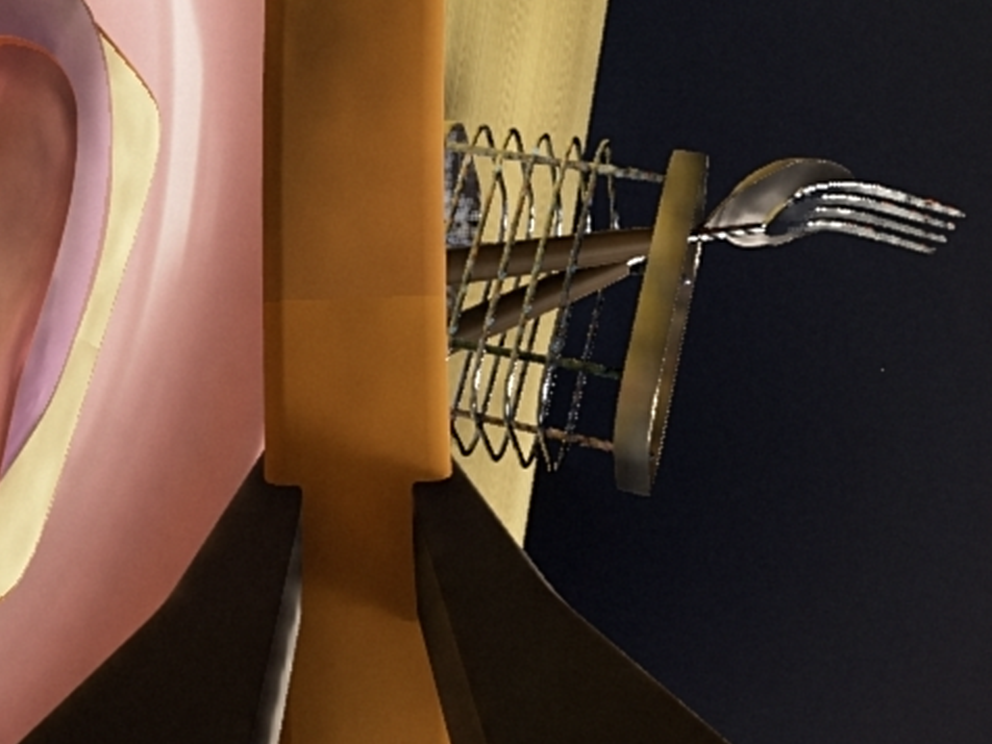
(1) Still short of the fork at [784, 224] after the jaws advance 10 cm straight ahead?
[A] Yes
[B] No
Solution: A
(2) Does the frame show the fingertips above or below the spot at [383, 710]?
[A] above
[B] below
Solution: A
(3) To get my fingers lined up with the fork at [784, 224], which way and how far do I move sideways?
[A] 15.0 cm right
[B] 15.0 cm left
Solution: A
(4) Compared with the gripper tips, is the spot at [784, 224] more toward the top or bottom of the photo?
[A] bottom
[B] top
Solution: B
